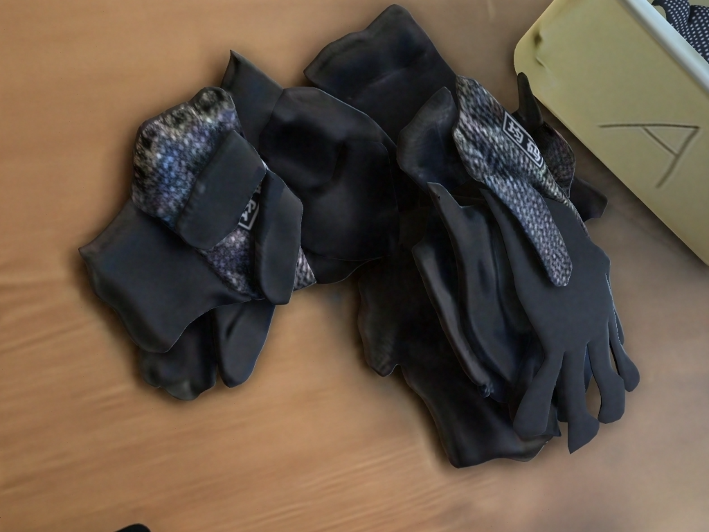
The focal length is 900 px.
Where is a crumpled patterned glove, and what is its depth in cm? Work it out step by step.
Position in the image: (233, 213)
Edges: (94, 294), (274, 173)
Span in pixels = sqrt((274 - 94)**2 + (294 - 173)**2) = 217 px
Actual span ~ 12.4 cm
Depth = focal length * actual span / span in pixels = 900 * 12.4 / 217 = 51.4 cm
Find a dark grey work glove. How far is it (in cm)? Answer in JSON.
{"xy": [581, 319], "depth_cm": 54.6}
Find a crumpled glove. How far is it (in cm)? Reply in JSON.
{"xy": [494, 142], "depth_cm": 54.6}
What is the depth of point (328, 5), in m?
0.604
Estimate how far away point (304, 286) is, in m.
0.536
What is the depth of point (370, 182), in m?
0.546
